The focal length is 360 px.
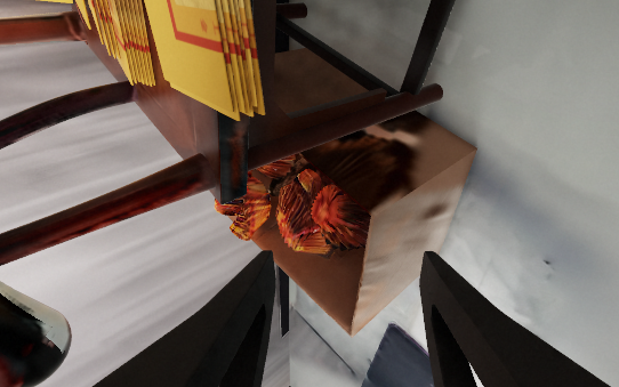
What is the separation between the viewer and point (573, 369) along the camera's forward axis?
5.3cm

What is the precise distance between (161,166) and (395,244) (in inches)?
24.12

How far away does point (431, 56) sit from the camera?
1.778 feet

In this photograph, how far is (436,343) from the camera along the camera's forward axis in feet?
0.301

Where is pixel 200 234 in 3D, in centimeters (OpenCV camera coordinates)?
(-31.1, 11.7, 110.3)

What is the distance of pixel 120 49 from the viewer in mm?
410

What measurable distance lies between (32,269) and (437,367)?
3.223ft

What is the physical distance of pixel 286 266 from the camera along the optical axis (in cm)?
79.8

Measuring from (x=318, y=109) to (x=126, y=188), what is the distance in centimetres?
23.6

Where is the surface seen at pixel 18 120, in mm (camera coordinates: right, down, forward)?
(-328, -86, 444)

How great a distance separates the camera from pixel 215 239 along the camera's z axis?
3.781 ft

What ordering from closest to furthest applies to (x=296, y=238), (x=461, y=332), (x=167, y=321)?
(x=461, y=332) < (x=296, y=238) < (x=167, y=321)

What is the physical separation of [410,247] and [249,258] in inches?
30.80

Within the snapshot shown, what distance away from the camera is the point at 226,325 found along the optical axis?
2.78 inches

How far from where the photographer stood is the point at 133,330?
112.6 centimetres

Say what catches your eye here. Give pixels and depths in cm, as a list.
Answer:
- yellow sheets (110, 40): 41.0 cm

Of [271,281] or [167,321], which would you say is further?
[167,321]

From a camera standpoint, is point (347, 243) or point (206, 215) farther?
point (206, 215)
